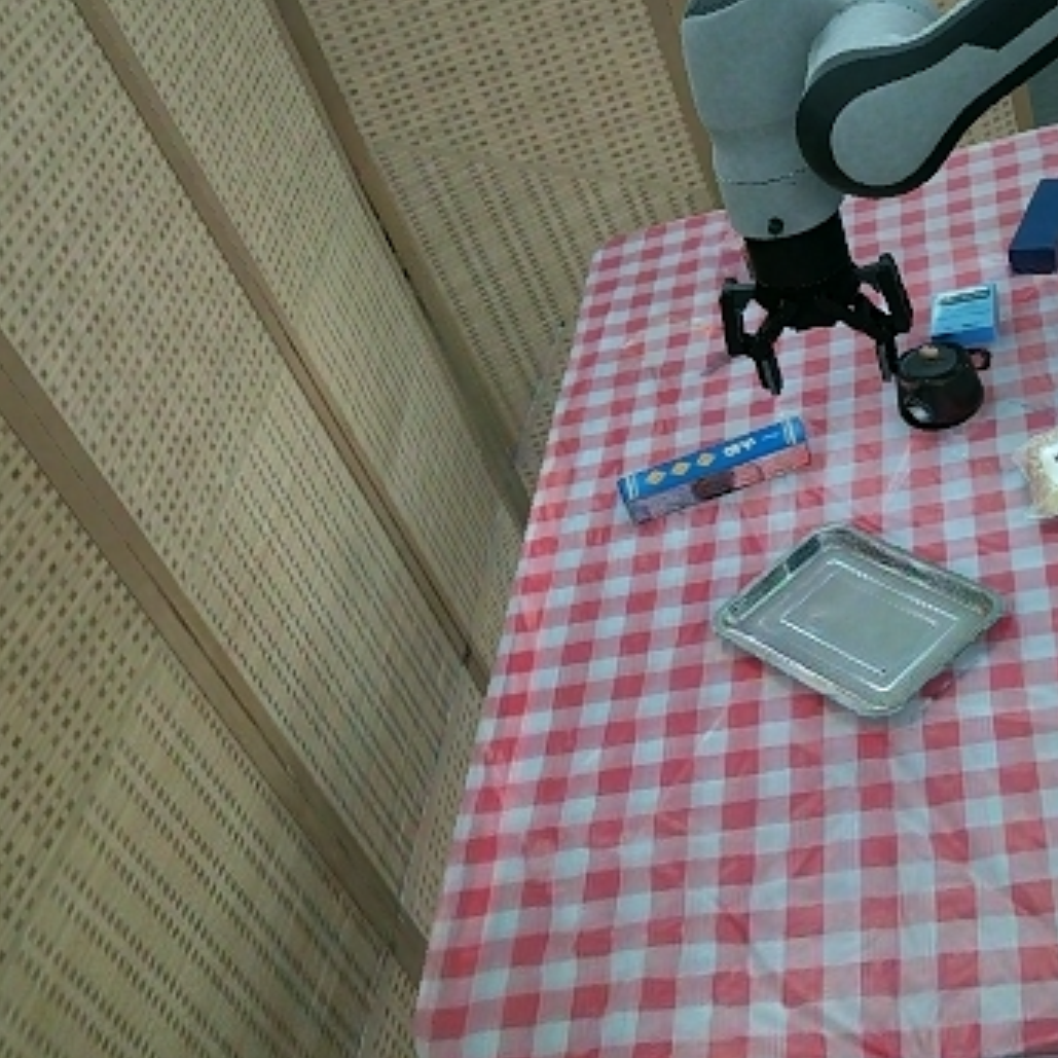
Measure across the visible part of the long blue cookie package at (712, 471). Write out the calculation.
Actual size ≈ 23.7 cm
Edges: (614, 507), (813, 436)
Size in the image = √((813 − 614)² + (507 − 436)²) = 211 px
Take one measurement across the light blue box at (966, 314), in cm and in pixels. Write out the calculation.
Actual size ≈ 8.0 cm
Edges: (931, 314), (998, 314)
Size in the image = 998 − 931 = 67 px
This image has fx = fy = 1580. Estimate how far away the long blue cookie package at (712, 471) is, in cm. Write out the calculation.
Distance = focal length × actual size / size in the image = 1580 × 23.7 / 211 = 177.5 cm
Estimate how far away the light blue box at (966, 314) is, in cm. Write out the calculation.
Distance = focal length × actual size / size in the image = 1580 × 8.0 / 67 = 188.7 cm
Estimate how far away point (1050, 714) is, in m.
1.371
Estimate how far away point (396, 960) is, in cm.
189.0
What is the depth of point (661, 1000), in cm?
127.0
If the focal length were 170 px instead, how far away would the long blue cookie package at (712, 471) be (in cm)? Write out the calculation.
Distance = focal length × actual size / size in the image = 170 × 23.7 / 211 = 19.1 cm
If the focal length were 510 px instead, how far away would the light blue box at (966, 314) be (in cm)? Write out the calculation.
Distance = focal length × actual size / size in the image = 510 × 8.0 / 67 = 60.9 cm
